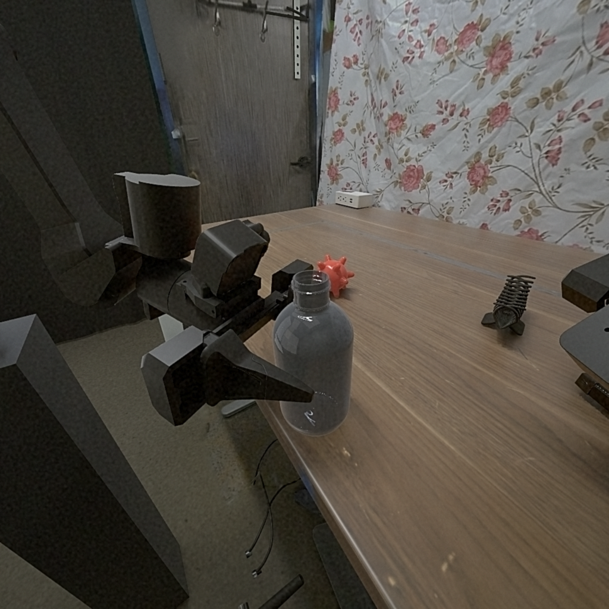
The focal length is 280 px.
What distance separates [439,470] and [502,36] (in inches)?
35.52

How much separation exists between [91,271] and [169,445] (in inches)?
46.93

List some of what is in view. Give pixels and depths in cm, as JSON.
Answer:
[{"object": "white power strip box", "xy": [353, 196], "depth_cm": 101.7}, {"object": "red spiky ball", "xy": [333, 269], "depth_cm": 42.8}, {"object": "clear bottle", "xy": [313, 340], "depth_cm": 18.2}, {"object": "black hair clip", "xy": [511, 304], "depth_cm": 31.3}]

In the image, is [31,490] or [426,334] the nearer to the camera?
[426,334]

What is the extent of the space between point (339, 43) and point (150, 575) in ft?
5.460

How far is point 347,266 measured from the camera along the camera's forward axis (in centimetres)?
55.8

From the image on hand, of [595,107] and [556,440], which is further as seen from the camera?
[595,107]

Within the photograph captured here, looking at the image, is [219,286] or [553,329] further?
[553,329]

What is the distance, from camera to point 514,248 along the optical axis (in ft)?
2.000

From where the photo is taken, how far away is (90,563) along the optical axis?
53.0 cm

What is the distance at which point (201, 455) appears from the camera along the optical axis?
1.131 metres

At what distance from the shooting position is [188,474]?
1065 mm

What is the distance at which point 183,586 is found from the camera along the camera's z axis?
747 mm

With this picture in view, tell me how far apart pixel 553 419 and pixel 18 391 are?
59.3 centimetres

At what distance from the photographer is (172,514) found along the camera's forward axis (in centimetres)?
95.1

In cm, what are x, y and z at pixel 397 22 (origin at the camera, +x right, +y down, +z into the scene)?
(26.6, -80.8, 79.0)

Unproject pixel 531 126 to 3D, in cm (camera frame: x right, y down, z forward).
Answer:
(51.1, -40.0, 62.0)

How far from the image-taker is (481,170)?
72.3cm
